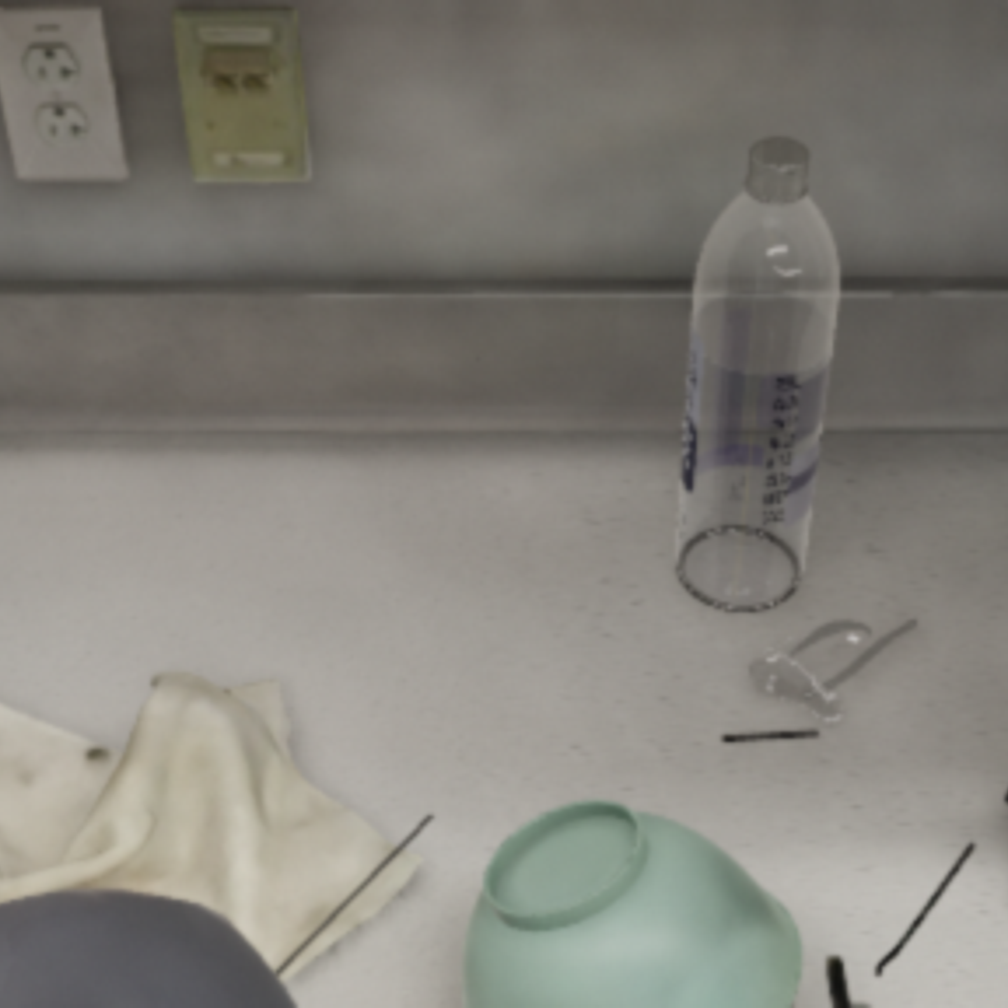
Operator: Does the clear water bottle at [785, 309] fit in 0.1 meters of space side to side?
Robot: yep
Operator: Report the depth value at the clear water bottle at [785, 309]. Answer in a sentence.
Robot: The distance between the lens and the clear water bottle at [785, 309] is 1.050 meters.
